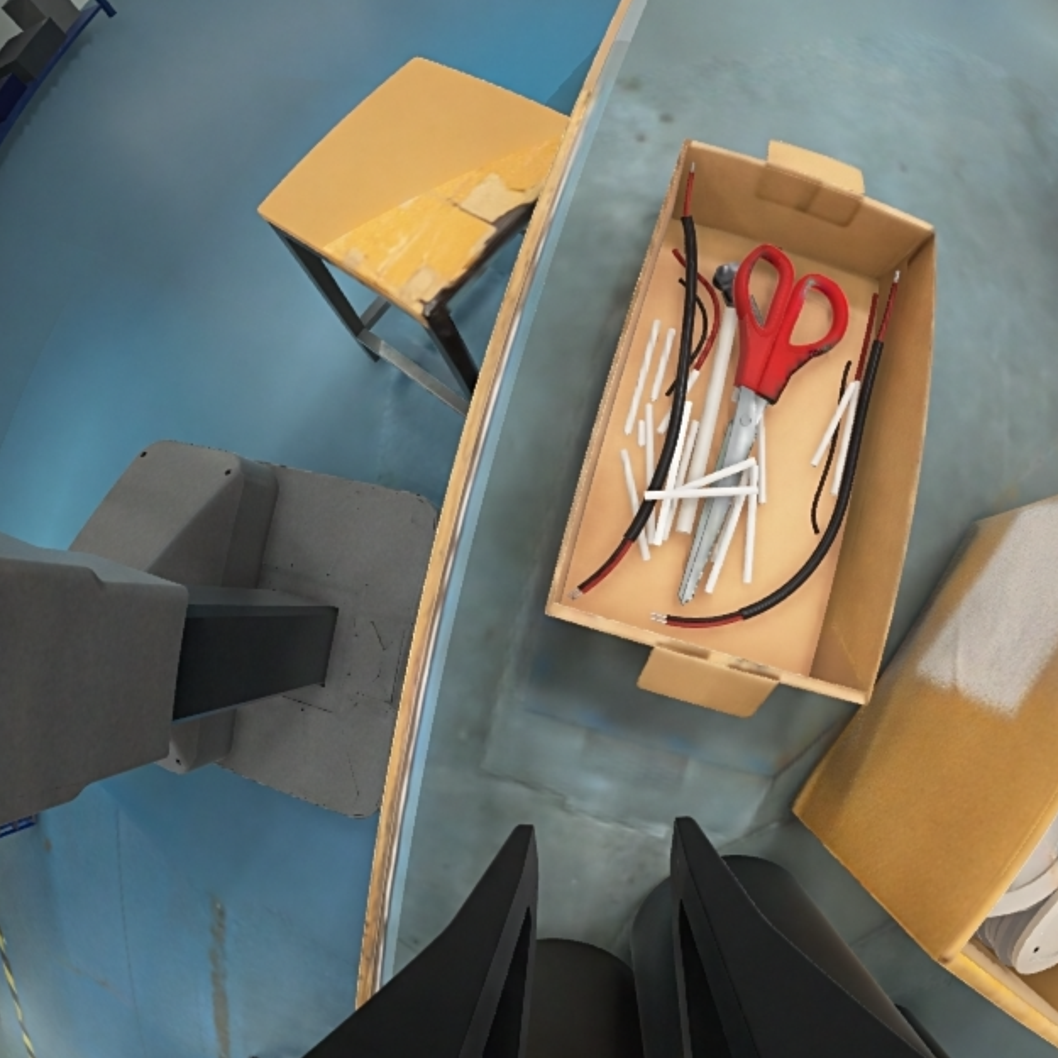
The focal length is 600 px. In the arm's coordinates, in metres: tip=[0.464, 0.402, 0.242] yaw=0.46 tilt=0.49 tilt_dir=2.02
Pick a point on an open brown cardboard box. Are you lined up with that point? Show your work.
Open brown cardboard box: at (925, 837)
Going straight down, the gripper lands at: (601, 702)
Error right in the picture ≈ 0.107 m
Error up in the picture ≈ -0.033 m
Picture right, in the arm's axes = (cos(yaw), sin(yaw)) = (cos(0.46), sin(0.46)) = (0.896, 0.444)
Picture up, in the arm's axes = (-sin(yaw), cos(yaw)) = (-0.444, 0.896)
Move = error right × picture right + error up × picture up = 0.107 × (0.896, 0.444) + (-0.033) × (-0.444, 0.896) = (0.111, 0.018) m
Goal = tip + move = (0.464, 0.402) + (0.111, 0.018) = (0.575, 0.420) m
Distance to move = √(0.111² + 0.018²) = 0.112 m
Lined up (within 0.02 m)? 0.112 ≥ 0.02, so no
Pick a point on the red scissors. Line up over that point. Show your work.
Red scissors: at (759, 376)
Going straight down, the gripper lands at: (601, 702)
Error right in the picture ≈ 0.073 m
Error up in the picture ≈ 0.149 m
Picture right, in the arm's axes = (cos(yaw), sin(yaw)) = (cos(0.46), sin(0.46)) = (0.896, 0.444)
Picture up, in the arm's axes = (-sin(yaw), cos(yaw)) = (-0.444, 0.896)
Move = error right × picture right + error up × picture up = 0.073 × (0.896, 0.444) + 0.149 × (-0.444, 0.896) = (-0.001, 0.166) m
Goal = tip + move = (0.464, 0.402) + (-0.001, 0.166) = (0.463, 0.568) m
Distance to move = √((-0.001)² + 0.166²) = 0.166 m
Lined up before the move (within 0.02 m)? 0.166 ≥ 0.02, so no
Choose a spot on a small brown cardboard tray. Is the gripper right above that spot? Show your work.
Small brown cardboard tray: at (847, 583)
Going straight down, the gripper lands at: (601, 702)
Error right in the picture ≈ 0.111 m
Error up in the picture ≈ 0.055 m
Picture right, in the arm's axes = (cos(yaw), sin(yaw)) = (cos(0.46), sin(0.46)) = (0.896, 0.444)
Picture up, in the arm's axes = (-sin(yaw), cos(yaw)) = (-0.444, 0.896)
Move = error right × picture right + error up × picture up = 0.111 × (0.896, 0.444) + 0.055 × (-0.444, 0.896) = (0.075, 0.099) m
Goal = tip + move = (0.464, 0.402) + (0.075, 0.099) = (0.539, 0.501) m
Distance to move = √(0.075² + 0.099²) = 0.124 m
Lined up (within 0.02 m)? 0.124 ≥ 0.02, so no
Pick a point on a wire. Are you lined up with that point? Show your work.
Wire: at (686, 351)
Going straight down, the gripper lands at: (601, 702)
Error right in the picture ≈ 0.041 m
Error up in the picture ≈ 0.163 m
Picture right, in the arm's axes = (cos(yaw), sin(yaw)) = (cos(0.46), sin(0.46)) = (0.896, 0.444)
Picture up, in the arm's axes = (-sin(yaw), cos(yaw)) = (-0.444, 0.896)
Move = error right × picture right + error up × picture up = 0.041 × (0.896, 0.444) + 0.163 × (-0.444, 0.896) = (-0.036, 0.164) m
Goal = tip + move = (0.464, 0.402) + (-0.036, 0.164) = (0.428, 0.566) m
Distance to move = √((-0.036)² + 0.164²) = 0.168 m
Lined up (within 0.02 m)? 0.168 ≥ 0.02, so no
